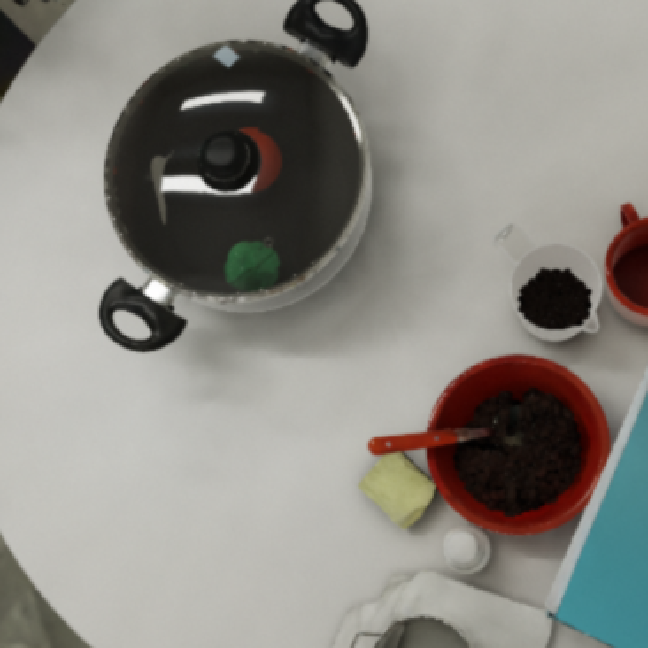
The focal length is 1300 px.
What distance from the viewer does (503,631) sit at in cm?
119.1

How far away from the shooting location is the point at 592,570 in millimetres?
1010

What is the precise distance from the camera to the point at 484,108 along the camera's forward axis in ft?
4.271

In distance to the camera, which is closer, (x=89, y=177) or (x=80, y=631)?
(x=80, y=631)

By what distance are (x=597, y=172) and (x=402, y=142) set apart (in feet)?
0.631

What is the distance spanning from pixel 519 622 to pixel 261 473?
28.3cm

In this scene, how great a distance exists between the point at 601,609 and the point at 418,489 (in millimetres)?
254

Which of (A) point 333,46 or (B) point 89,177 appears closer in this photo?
(A) point 333,46

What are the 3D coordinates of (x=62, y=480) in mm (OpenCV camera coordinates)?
(-262, 157, 1300)

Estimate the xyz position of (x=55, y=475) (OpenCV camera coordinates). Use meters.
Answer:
(-0.270, 0.152, 1.302)

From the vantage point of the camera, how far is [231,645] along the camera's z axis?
48.85 inches

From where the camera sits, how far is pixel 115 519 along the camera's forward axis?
128.3 centimetres

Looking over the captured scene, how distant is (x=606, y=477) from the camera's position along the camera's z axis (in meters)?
1.023

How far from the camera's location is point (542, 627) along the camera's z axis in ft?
3.895

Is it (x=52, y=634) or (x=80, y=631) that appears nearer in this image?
(x=80, y=631)

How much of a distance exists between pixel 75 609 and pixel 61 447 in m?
0.163

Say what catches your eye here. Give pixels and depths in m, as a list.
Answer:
- red bowl [462,411]: 1.224 m
- black pot [351,50]: 1.215 m
- glass lid [188,167]: 1.187 m
- yellow sponge [401,494]: 1.219 m

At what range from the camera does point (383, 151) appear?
4.300 ft
